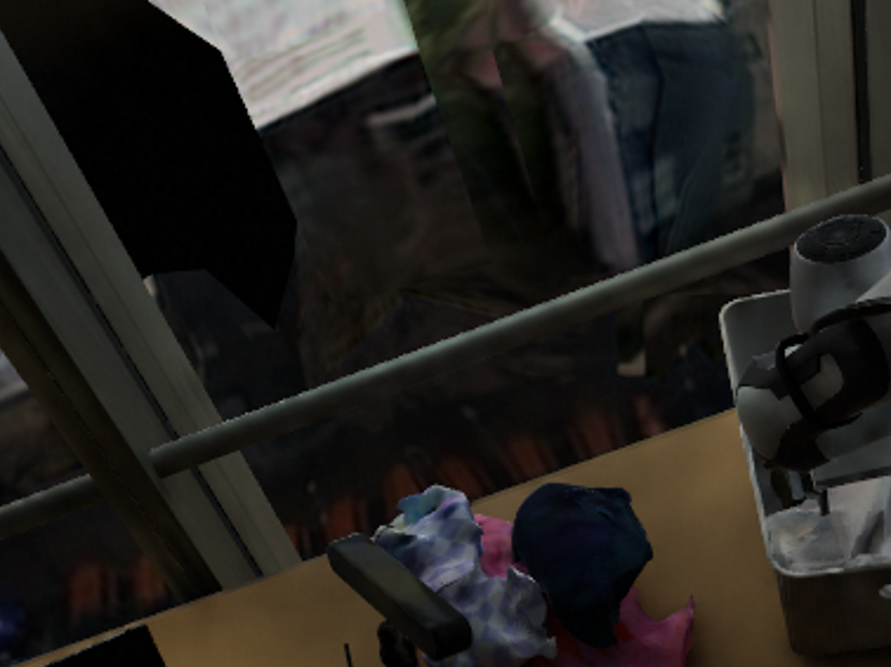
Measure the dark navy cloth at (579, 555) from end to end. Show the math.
Real size ~ 14.6 cm
Opposite edges: (512, 528), (636, 579)
Apparent size = sqrt((636 - 512)**2 + (579 - 528)**2) = 134 px
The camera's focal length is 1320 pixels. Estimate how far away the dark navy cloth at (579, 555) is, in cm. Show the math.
Depth = focal length * real size / apparent size = 1320 * 14.6 / 134 = 143.8 cm
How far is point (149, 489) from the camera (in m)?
1.57
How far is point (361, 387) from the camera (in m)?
1.57
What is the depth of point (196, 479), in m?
1.81
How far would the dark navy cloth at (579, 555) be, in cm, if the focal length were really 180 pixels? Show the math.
Depth = focal length * real size / apparent size = 180 * 14.6 / 134 = 19.6 cm
